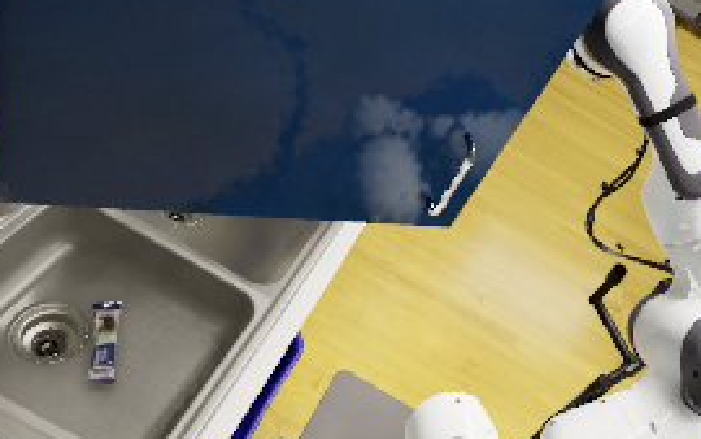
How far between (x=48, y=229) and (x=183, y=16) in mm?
989

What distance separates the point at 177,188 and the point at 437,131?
0.250 meters

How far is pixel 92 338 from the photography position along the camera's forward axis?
1.378m

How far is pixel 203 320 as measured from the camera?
1.448 meters

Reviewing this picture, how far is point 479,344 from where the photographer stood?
8.443 feet

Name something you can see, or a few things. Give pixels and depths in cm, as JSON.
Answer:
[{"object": "snack bar", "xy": [107, 331], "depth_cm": 137.6}]

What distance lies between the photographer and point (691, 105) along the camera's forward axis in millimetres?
688

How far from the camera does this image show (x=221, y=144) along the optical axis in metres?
0.652

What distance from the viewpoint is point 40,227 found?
1391 mm

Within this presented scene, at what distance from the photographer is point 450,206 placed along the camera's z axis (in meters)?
0.790

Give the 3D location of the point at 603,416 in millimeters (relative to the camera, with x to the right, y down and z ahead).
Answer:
(298, 228, 786)

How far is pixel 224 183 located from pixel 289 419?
1.621 metres

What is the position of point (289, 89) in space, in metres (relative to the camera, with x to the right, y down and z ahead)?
(-0.047, -0.114, 0.611)

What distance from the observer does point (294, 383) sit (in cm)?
226.8
